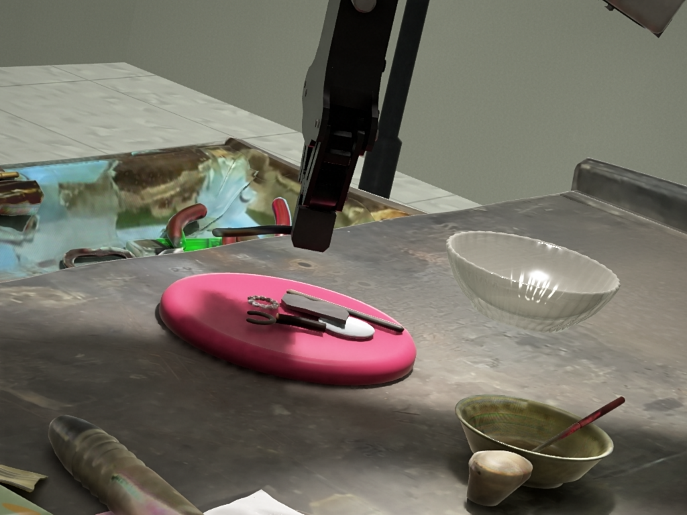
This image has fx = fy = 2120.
Q1. quick check: the black stand near x=376, y=184 or the red handled shears near x=174, y=221 closer to cam?
A1. The red handled shears.

Q2. What's the range from the camera to the thin rod near x=392, y=325, in centimeters?
A2. 102.0 centimeters.

Q3. Is the ribbed cylinder near x=86, y=461 farther from the camera than the small rod near x=280, y=227?
A3. No.

Q4. What's the z-distance of the translucent glass dish near x=559, y=281 from the camera, in centimeters?
A4. 115.6 centimeters.

